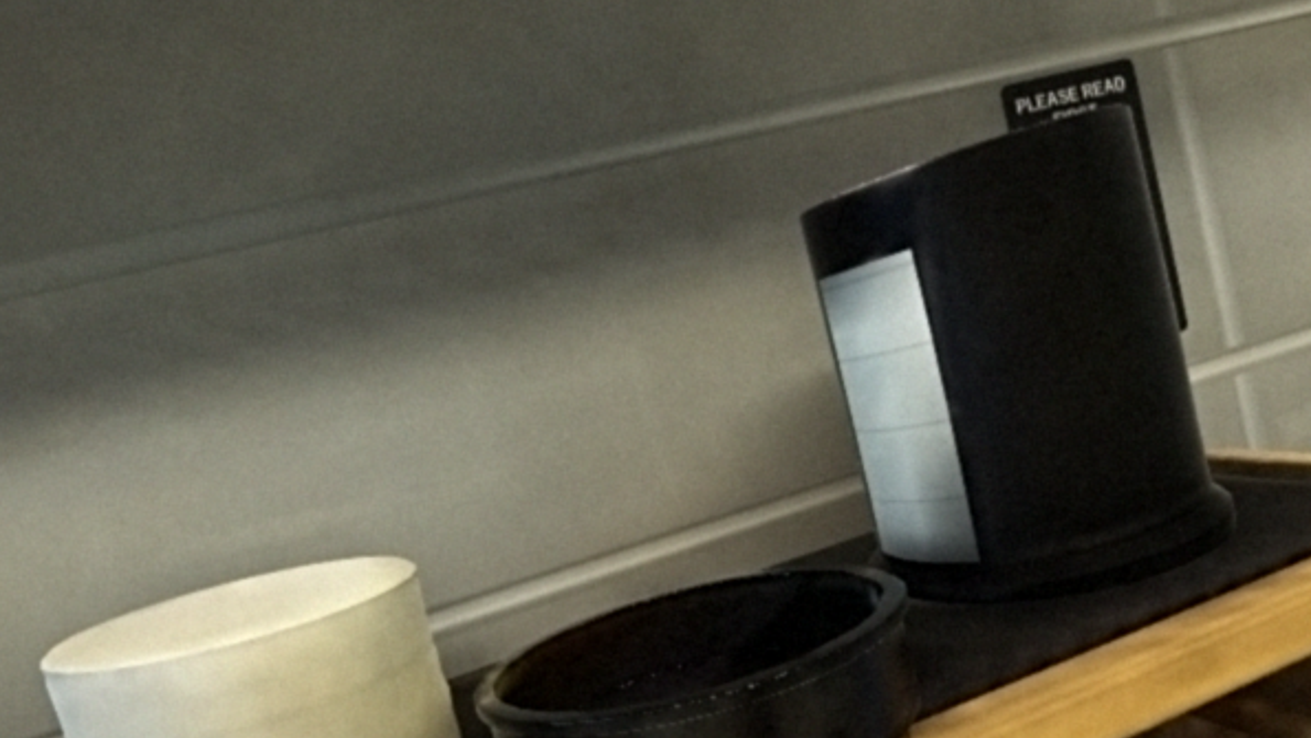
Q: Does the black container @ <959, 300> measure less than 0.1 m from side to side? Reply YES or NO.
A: YES
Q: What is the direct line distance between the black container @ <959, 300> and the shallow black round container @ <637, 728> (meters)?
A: about 0.103 m
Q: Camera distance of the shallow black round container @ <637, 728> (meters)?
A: about 0.144 m
